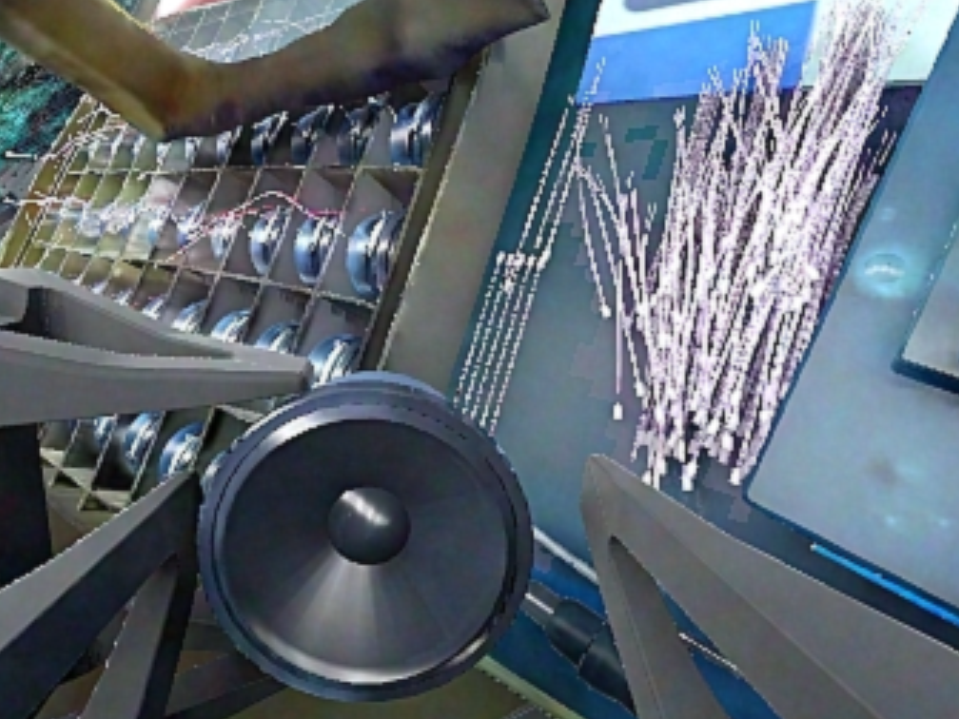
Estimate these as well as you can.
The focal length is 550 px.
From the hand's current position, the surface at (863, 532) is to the right.
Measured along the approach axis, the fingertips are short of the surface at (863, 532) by 0.9 cm.
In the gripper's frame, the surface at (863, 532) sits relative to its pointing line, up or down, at 2.7 cm down.
